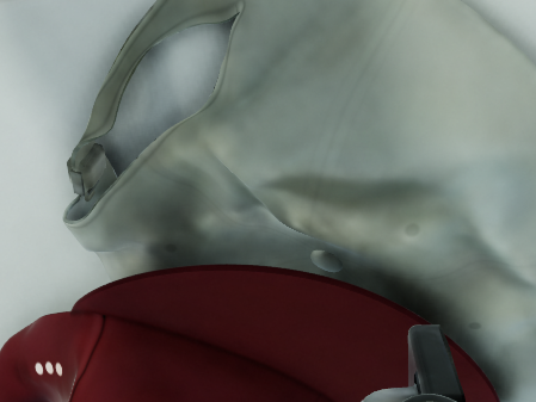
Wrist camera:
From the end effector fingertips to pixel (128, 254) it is one hundred seventy-nine millimetres.
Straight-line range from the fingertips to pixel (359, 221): ninety-five millimetres.
